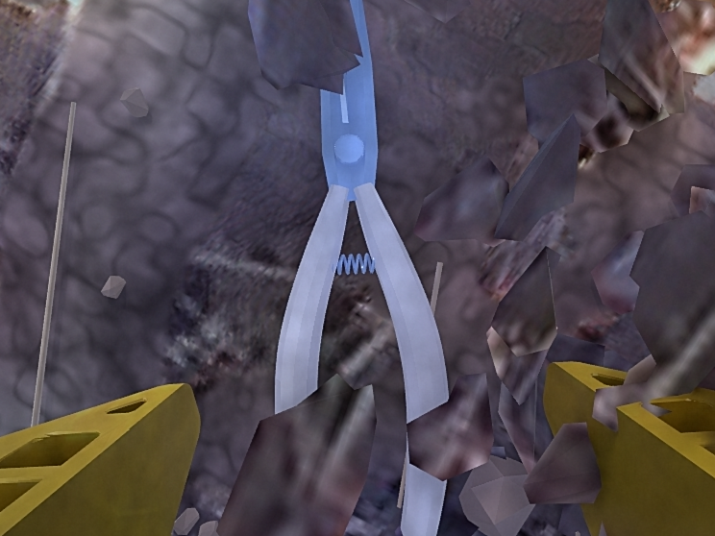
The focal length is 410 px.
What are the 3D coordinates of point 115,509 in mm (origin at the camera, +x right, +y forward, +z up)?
(-38, 71, -37)

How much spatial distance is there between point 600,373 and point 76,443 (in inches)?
3.82

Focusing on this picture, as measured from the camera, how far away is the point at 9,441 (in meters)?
0.072

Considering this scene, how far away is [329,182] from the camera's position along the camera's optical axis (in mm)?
115

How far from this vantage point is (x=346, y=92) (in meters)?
0.113

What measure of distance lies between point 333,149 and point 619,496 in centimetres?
9.7

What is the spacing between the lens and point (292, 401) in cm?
11.4

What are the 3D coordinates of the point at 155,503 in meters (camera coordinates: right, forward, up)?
(-0.037, 0.082, -0.042)

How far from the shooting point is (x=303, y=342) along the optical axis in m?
0.114

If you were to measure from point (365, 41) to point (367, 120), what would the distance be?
0.076 ft

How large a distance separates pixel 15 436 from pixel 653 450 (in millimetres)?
101

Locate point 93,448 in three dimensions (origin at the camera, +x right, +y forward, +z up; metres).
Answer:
(-0.041, 0.068, -0.027)

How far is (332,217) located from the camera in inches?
4.41

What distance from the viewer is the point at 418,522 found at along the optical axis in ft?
0.383

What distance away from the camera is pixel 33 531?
55 millimetres

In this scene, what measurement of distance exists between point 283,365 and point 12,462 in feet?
0.188

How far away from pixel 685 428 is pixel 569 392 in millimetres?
18

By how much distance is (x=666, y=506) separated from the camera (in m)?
0.060
